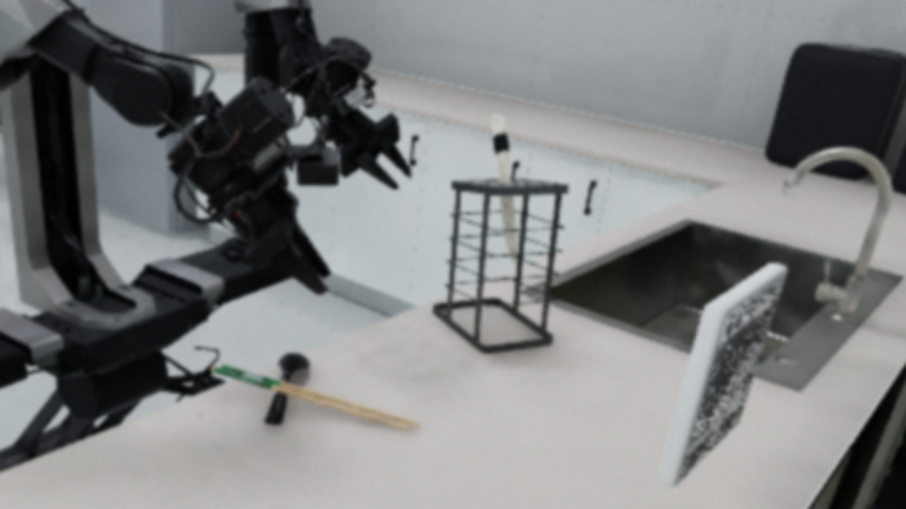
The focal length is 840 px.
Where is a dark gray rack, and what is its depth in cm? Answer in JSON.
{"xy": [469, 186], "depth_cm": 110.2}
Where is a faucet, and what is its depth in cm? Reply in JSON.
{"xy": [852, 295], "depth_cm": 135.6}
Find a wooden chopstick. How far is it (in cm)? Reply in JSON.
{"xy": [240, 373], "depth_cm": 95.4}
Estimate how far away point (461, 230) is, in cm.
284.3
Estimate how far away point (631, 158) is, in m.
2.400
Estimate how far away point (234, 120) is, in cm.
78.5
